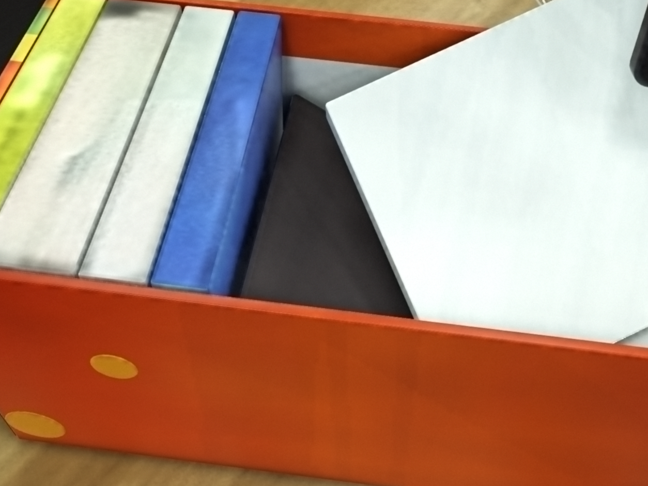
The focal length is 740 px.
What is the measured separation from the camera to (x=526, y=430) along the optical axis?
184 mm

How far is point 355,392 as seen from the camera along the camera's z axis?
0.588 ft

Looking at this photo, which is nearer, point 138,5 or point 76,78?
point 76,78

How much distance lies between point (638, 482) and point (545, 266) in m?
0.066

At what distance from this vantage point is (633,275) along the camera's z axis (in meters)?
0.193

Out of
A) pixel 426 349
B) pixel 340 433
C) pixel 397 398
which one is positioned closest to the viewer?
pixel 426 349

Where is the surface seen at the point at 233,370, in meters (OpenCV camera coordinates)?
(-0.022, 0.031, 0.178)

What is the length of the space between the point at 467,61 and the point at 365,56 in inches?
1.46

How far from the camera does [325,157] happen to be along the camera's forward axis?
0.753 ft

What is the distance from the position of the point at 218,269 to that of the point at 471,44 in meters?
0.097

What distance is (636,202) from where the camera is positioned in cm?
19.6

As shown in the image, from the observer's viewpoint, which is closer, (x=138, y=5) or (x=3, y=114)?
(x=3, y=114)

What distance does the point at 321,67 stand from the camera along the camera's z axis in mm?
233

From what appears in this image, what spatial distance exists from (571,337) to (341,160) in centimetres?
8.9

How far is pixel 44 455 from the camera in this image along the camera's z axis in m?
0.230

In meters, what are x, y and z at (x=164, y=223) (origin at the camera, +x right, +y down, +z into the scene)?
(-0.037, -0.005, 0.170)

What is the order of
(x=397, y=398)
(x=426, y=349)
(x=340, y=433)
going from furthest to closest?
(x=340, y=433)
(x=397, y=398)
(x=426, y=349)

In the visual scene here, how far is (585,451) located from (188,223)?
0.382 ft

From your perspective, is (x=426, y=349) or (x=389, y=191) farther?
(x=389, y=191)

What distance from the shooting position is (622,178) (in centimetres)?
19.7

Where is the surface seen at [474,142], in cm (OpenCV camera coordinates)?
(4.1, -2.7, 20.0)

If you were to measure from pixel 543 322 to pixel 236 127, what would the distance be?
9.4cm

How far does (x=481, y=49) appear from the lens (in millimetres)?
204
